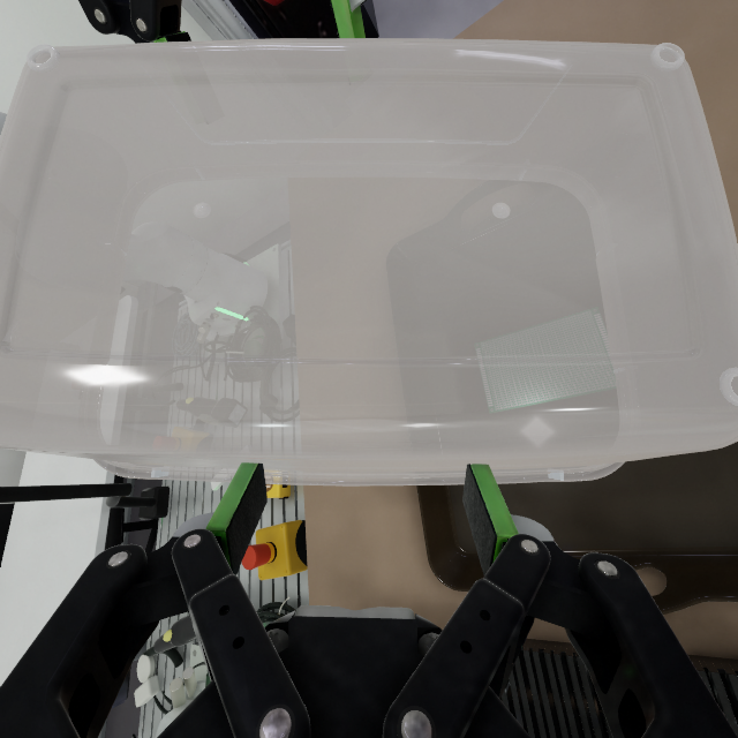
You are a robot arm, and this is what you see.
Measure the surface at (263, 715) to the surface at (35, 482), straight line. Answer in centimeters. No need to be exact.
147

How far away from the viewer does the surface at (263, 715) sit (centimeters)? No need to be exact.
6

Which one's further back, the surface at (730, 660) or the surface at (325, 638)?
surface at (730, 660)

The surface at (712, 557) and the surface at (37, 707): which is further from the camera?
surface at (712, 557)

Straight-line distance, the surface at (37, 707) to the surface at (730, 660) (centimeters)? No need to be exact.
38

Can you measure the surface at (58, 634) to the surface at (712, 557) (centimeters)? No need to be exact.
37

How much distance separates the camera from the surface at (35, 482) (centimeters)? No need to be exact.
108

